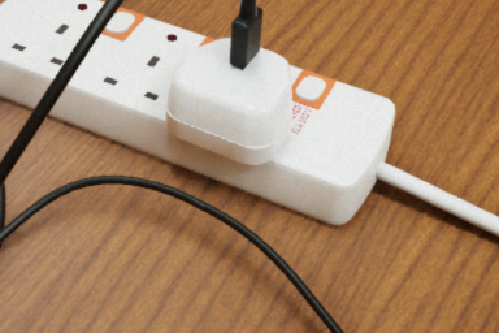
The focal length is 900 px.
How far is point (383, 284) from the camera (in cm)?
38.8
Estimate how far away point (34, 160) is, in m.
0.431
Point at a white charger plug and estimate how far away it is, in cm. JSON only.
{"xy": [260, 94], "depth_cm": 37.9}
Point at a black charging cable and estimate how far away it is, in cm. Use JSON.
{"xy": [82, 48], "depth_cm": 24.8}
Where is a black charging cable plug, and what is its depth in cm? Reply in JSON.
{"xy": [246, 51], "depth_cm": 38.0}
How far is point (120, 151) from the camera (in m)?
0.436
